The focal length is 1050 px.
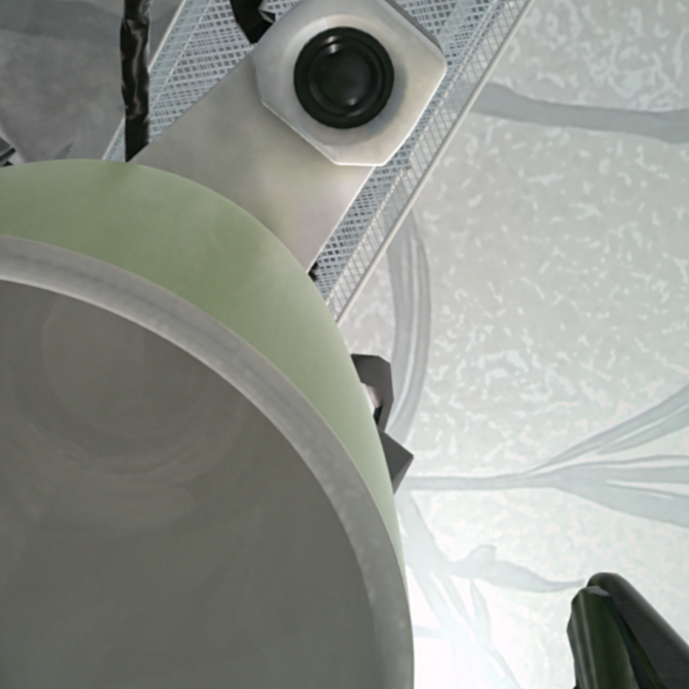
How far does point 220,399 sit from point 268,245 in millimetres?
62

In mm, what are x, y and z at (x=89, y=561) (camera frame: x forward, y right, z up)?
(178, -43, -36)

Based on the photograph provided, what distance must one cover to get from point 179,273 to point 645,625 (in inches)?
1.96

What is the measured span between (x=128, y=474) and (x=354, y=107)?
0.085 metres

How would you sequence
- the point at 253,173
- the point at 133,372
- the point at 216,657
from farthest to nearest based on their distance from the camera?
the point at 253,173, the point at 133,372, the point at 216,657

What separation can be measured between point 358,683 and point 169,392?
0.285ft

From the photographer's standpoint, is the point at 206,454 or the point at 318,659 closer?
the point at 318,659

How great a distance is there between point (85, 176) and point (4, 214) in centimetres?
2.7

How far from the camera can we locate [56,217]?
91mm

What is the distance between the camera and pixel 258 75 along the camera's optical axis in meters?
0.206

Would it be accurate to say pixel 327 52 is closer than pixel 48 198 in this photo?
No

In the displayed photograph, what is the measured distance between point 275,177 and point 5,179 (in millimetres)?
126

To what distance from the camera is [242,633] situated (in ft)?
0.501

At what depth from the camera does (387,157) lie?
0.211 m

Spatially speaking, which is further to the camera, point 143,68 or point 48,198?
point 143,68

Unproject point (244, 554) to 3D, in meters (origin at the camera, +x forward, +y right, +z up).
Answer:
(0.170, -0.016, -0.034)

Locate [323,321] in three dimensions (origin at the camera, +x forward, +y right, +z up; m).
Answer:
(0.119, -0.002, 0.003)

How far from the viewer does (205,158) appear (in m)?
0.228

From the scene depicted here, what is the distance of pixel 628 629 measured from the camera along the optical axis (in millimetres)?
90

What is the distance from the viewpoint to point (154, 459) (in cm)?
18.9

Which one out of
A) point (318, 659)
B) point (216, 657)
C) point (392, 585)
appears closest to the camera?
point (392, 585)

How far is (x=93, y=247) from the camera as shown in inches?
3.40

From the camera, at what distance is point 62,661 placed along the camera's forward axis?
157 millimetres
